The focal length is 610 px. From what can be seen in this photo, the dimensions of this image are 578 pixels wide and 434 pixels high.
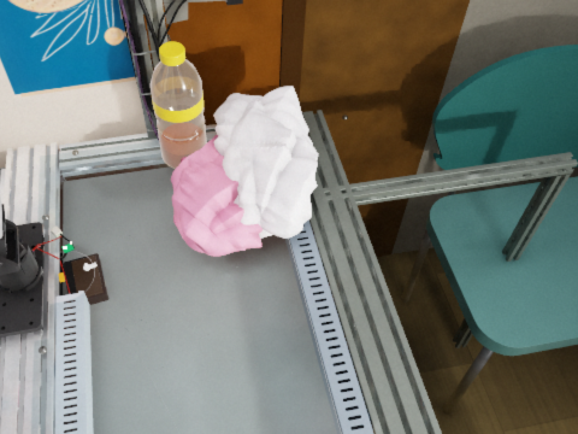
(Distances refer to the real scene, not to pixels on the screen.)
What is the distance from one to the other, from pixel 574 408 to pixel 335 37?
3.933ft

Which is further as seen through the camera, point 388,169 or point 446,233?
point 388,169

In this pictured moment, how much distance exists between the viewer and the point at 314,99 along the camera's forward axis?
1362 mm

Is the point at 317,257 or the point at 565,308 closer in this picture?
the point at 317,257

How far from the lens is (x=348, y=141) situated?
149.7cm

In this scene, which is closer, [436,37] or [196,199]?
[196,199]

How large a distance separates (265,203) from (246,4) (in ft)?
1.363

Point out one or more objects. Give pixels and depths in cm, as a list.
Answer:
- pink cloth (202,232): 97.4 cm
- bottle (174,77): 94.2 cm

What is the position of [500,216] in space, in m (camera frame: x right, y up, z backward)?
(0.514, 0.001, -1.498)

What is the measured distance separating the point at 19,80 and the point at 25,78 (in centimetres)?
1.0

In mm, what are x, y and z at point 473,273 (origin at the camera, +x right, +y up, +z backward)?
(419, -127, -1393)

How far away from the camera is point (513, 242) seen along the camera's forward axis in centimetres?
139.1

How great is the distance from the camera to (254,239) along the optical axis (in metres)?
0.990

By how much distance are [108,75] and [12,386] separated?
0.532m

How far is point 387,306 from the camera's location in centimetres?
96.2

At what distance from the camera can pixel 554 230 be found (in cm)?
147.7

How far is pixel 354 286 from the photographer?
3.197 feet

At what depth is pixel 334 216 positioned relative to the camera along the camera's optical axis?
1.071m
